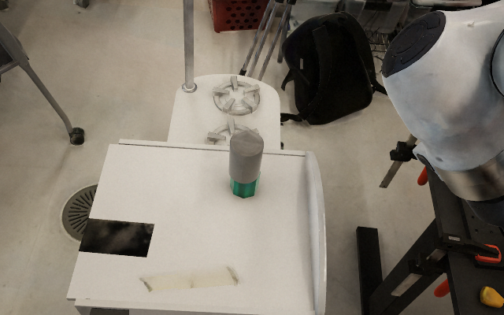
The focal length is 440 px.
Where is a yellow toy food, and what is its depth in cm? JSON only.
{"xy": [494, 299], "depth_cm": 66.4}
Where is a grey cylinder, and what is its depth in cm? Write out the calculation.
Position in the image: (240, 169)
Edges: (244, 183), (247, 130)
Apparent span = sqrt((247 - 244)**2 + (183 - 130)**2) = 53 px
True span ~ 7.3 cm
Depth = focal length * true span / apparent span = 440 * 7.3 / 53 = 60.6 cm
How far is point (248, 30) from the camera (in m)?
2.189
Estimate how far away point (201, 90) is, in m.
1.285
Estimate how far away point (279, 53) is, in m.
2.016
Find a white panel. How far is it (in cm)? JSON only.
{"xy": [315, 209], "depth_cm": 58.1}
